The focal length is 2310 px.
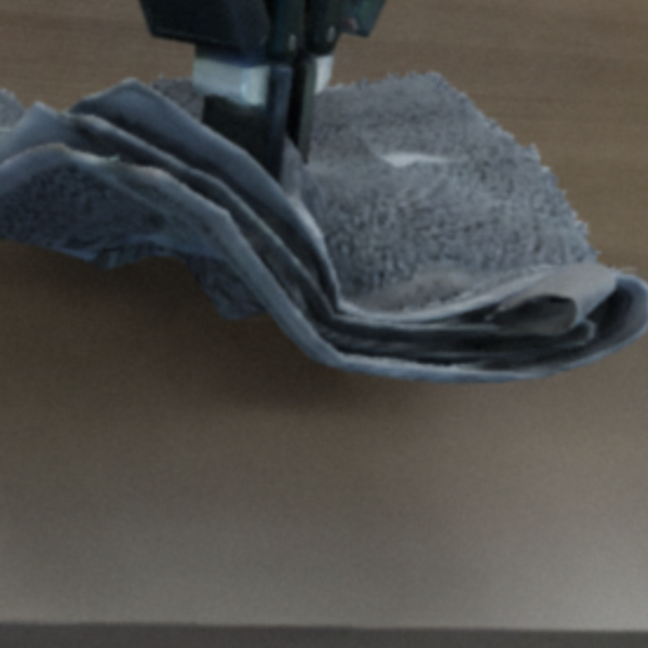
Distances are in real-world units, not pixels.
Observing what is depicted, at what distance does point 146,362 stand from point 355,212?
98 mm

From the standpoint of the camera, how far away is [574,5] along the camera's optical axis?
3.559 ft

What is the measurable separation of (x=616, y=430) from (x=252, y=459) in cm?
11.4

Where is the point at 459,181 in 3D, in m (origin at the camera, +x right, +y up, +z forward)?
(0.037, 0.039, 0.625)

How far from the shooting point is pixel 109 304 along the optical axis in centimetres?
69.0

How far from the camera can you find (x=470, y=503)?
66.0 centimetres

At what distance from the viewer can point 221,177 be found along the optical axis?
1.885 ft

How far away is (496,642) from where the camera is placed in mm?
632

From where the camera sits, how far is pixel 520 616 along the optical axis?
2.077 ft

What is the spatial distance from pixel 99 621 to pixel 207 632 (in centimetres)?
2.9

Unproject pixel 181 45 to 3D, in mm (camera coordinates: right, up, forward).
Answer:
(-62, 122, 1006)

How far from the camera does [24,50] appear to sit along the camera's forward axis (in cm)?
98.3

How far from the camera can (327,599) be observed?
2.049ft

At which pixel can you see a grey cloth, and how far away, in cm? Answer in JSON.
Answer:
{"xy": [435, 280], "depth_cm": 60.2}

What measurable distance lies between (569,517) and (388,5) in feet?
1.458
